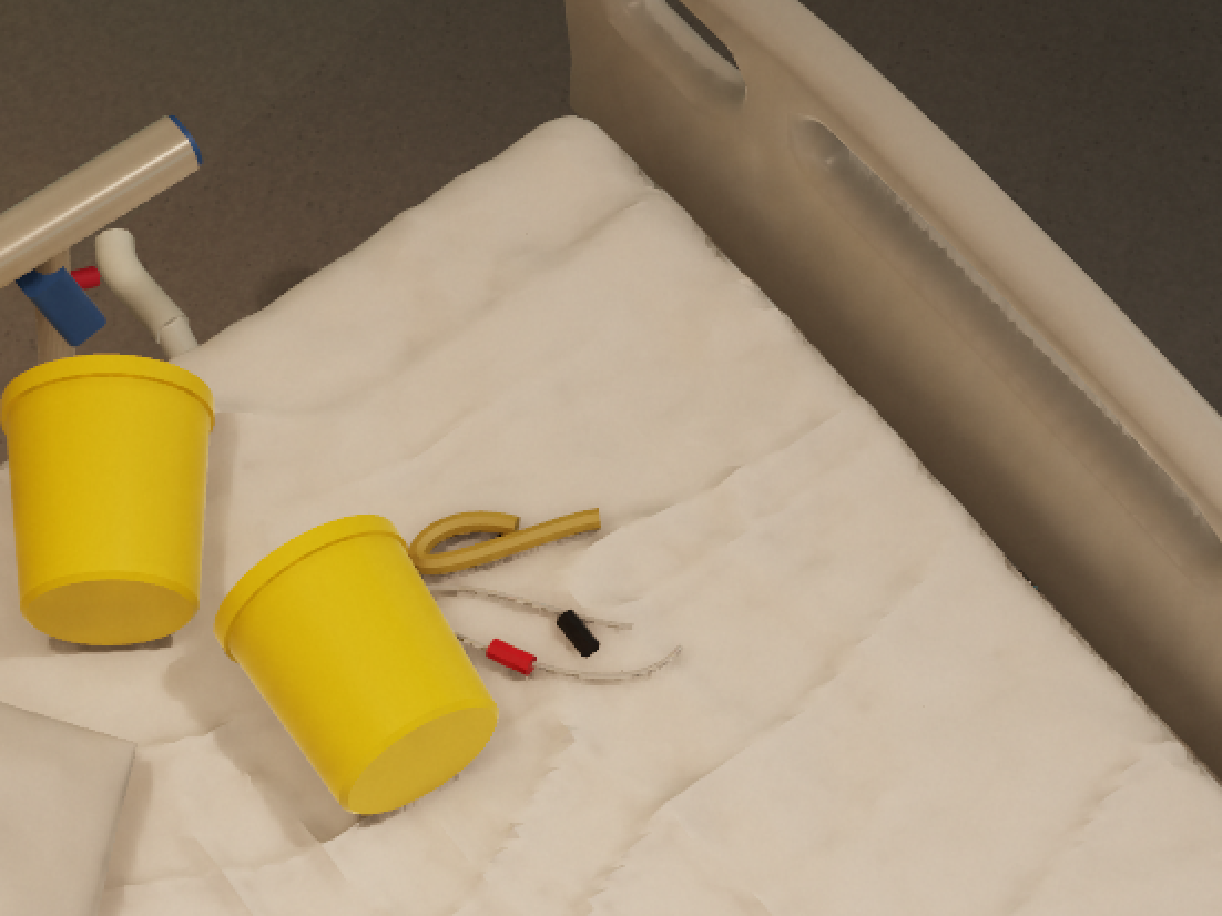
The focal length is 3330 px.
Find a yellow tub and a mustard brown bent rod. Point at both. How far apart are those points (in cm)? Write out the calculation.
Yellow tub: at (398, 726), depth: about 193.5 cm
Mustard brown bent rod: at (484, 517), depth: about 211.0 cm
Gap across the image: about 12.7 cm
Depth gap = 211.0 - 193.5 = 17.5 cm
Distance = sqrt(gap across the image^2 + depth gap^2) = sqrt(12.7^2 + 17.5^2) = 21.6 cm
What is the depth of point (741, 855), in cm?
201.1
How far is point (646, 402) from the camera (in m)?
2.18
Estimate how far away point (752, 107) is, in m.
2.15
